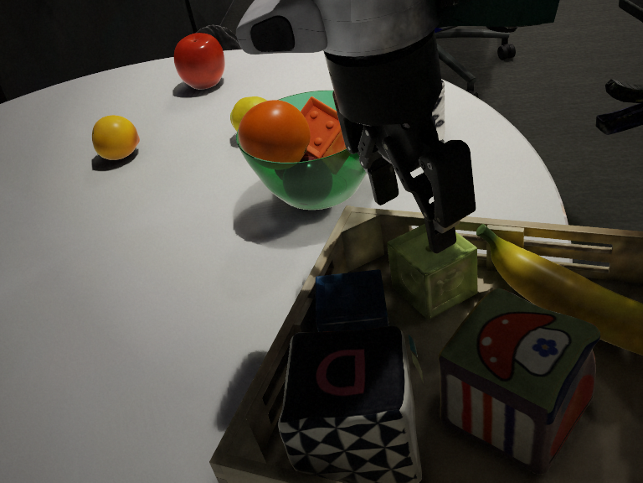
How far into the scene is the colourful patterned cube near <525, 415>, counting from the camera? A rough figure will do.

Approximately 40 centimeters

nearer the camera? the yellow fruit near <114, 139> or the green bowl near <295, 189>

The green bowl

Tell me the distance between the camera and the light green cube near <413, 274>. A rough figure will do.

Approximately 55 centimeters

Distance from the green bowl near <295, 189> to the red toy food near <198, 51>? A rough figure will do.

Approximately 40 centimeters

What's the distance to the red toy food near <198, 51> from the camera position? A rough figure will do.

Approximately 96 centimeters

